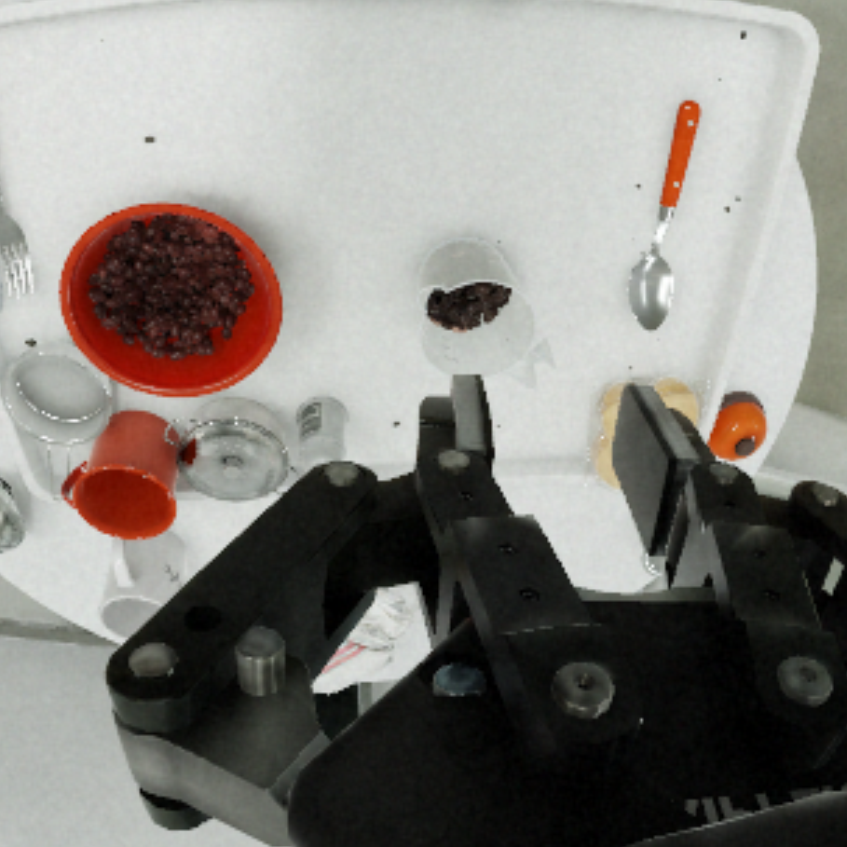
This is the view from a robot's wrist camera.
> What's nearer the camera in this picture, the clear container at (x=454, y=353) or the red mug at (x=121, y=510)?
I'd say the clear container.
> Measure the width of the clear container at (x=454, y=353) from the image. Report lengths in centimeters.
I'd say 8.7 centimeters.
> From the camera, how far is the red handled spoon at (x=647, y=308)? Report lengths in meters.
It's roughly 0.602 meters from the lens.
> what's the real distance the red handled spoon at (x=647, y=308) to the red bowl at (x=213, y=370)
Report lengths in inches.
That's roughly 13.8 inches.
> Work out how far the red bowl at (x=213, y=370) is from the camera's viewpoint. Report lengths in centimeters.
57.8 centimeters, roughly.
